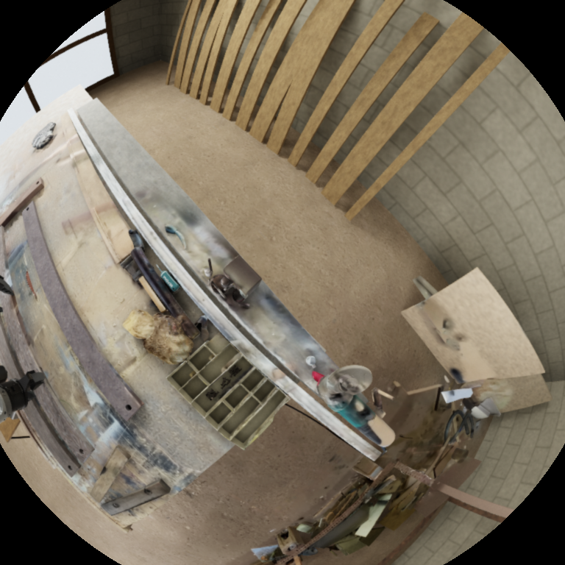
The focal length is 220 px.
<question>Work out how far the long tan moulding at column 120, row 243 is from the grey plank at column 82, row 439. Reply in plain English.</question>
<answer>Just about 537 mm.</answer>
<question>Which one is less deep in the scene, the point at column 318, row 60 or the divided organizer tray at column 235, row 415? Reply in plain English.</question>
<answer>That's the divided organizer tray at column 235, row 415.</answer>
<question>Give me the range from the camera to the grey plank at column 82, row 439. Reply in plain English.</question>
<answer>290 mm or so.</answer>
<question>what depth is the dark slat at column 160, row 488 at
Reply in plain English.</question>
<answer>331 mm, roughly.</answer>
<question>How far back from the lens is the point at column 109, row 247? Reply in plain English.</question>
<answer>Depth: 492 mm.</answer>
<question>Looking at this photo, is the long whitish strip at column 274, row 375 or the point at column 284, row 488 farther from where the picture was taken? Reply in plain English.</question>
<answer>The point at column 284, row 488 sits farther back.</answer>
